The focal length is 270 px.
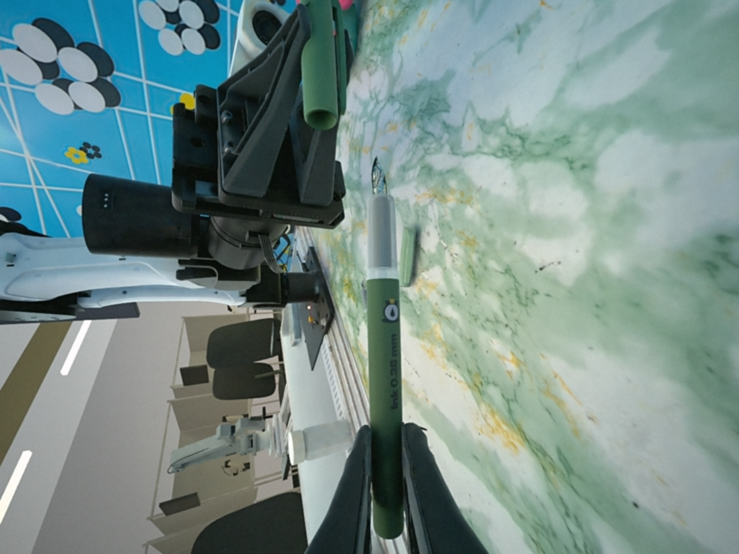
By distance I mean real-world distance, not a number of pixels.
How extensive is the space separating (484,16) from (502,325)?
21.7 centimetres

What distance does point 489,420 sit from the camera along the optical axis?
7.49 inches

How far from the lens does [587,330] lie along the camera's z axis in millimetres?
137

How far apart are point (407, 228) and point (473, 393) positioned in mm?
152

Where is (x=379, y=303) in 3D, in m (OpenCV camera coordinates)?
(0.003, 0.009, 0.091)

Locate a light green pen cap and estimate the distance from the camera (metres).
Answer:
(403,277), 0.267 metres

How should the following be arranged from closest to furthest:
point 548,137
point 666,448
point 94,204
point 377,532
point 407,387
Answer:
point 377,532 < point 666,448 < point 548,137 < point 94,204 < point 407,387

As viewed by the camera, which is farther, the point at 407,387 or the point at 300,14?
the point at 407,387

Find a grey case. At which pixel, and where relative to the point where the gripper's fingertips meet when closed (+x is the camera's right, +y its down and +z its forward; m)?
[293,311], offset (-0.215, 0.041, 0.659)

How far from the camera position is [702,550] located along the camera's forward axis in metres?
0.104

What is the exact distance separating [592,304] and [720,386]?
4.8 centimetres

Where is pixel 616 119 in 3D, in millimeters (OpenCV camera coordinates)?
(114, -73, 127)

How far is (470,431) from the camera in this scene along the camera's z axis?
0.206 meters

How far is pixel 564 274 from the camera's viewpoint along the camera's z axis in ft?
0.482

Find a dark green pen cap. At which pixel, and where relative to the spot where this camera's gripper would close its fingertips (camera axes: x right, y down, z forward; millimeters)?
[314,49], offset (-27, -140, 13)

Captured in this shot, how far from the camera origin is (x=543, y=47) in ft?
0.515

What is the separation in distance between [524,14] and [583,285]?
0.167 meters

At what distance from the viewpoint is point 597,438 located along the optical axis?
134 mm

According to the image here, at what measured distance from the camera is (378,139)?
0.339m

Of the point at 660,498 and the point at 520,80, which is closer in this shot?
the point at 660,498

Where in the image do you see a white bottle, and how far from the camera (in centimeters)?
[313, 437], 39.2 centimeters
